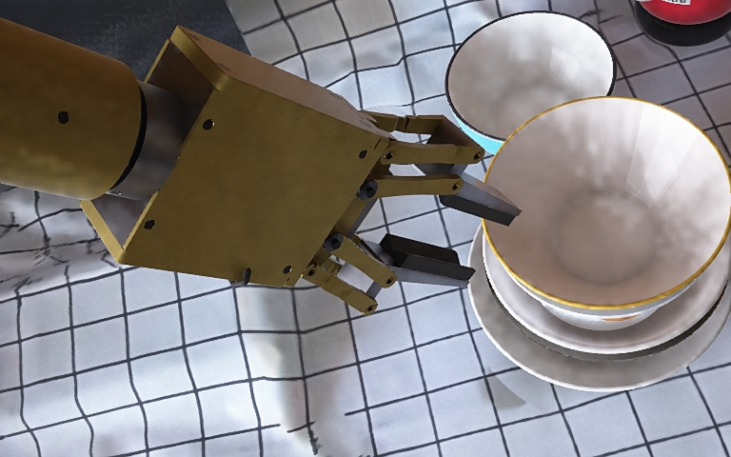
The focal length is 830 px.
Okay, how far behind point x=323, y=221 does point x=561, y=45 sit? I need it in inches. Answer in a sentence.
The extra depth of point x=561, y=45 over point x=323, y=221 is 14.2 in.

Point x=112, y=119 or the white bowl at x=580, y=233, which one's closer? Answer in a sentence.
Between the white bowl at x=580, y=233 and point x=112, y=119, the one that comes first in depth is point x=112, y=119.

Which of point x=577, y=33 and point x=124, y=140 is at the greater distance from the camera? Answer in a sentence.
Checking point x=577, y=33 against point x=124, y=140, the farther from the camera turns out to be point x=577, y=33.

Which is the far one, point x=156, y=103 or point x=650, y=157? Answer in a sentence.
For point x=156, y=103 versus point x=650, y=157, the deeper object is point x=650, y=157.

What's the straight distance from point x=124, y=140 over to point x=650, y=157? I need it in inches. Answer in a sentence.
The direct distance between point x=124, y=140 and point x=650, y=157 works out to 15.9 in.

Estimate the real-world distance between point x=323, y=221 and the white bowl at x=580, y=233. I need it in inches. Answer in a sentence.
distance from point x=323, y=221 to the white bowl at x=580, y=233 is roughly 11.0 in

